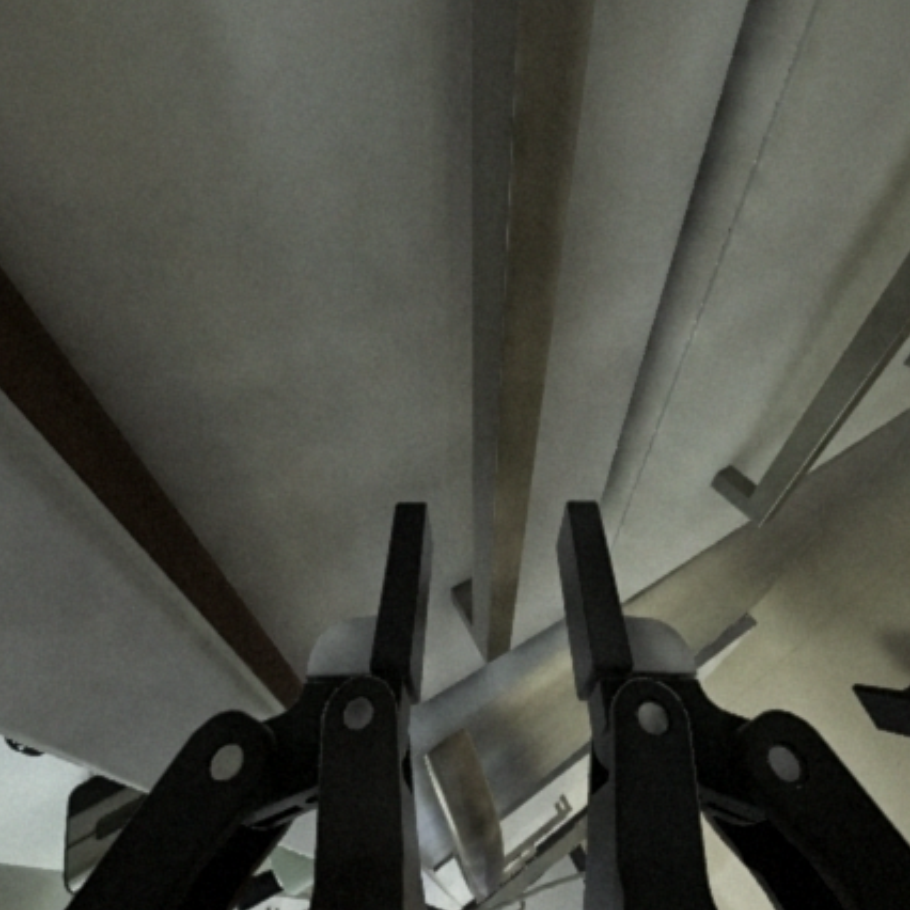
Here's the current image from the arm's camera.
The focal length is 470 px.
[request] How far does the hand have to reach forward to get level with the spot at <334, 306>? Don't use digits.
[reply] twenty-four millimetres
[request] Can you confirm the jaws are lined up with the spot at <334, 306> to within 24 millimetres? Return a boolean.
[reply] false
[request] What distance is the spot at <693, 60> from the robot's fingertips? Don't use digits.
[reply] one hundred nineteen millimetres
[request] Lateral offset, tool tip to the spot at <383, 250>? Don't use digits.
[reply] twenty-four millimetres to the left
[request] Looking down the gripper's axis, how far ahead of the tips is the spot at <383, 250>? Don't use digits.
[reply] thirty millimetres
